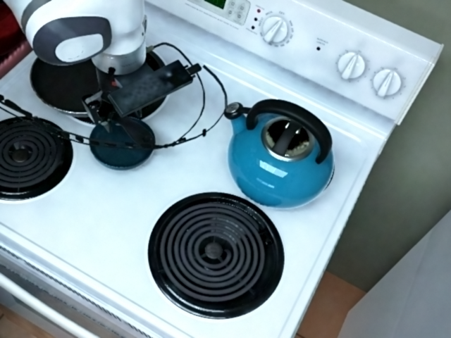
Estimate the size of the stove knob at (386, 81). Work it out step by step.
Real span ≈ 4.8 cm
Endpoints: (374, 86), (400, 77)
Apparent span = √((400 − 374)² + (86 − 77)²) = 28 px
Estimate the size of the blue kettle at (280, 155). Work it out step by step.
Real span ≈ 20.2 cm
Endpoints: (277, 99), (283, 209)
Apparent span = √((283 − 277)² + (209 − 99)²) = 110 px
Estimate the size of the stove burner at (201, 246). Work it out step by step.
Real span ≈ 18.6 cm
Endpoints: (163, 235), (263, 266)
Apparent span = √((263 − 163)² + (266 − 235)²) = 105 px
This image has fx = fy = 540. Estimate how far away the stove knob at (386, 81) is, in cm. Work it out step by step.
Depth = focal length × real span ÷ apparent span = 540 × 4.8 ÷ 28 = 92.6 cm
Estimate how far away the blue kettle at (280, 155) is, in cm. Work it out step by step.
Depth = focal length × real span ÷ apparent span = 540 × 20.2 ÷ 110 = 99.2 cm
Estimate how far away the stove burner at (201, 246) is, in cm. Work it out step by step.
Depth = focal length × real span ÷ apparent span = 540 × 18.6 ÷ 105 = 95.7 cm
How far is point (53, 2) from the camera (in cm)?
73.6
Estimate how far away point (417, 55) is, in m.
0.963
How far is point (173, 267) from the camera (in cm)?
94.2
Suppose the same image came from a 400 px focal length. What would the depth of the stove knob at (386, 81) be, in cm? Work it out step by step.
Depth = focal length × real span ÷ apparent span = 400 × 4.8 ÷ 28 = 68.6 cm
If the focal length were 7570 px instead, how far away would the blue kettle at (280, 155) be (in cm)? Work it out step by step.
Depth = focal length × real span ÷ apparent span = 7570 × 20.2 ÷ 110 = 1390.1 cm
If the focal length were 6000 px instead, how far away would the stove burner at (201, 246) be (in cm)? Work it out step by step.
Depth = focal length × real span ÷ apparent span = 6000 × 18.6 ÷ 105 = 1062.9 cm
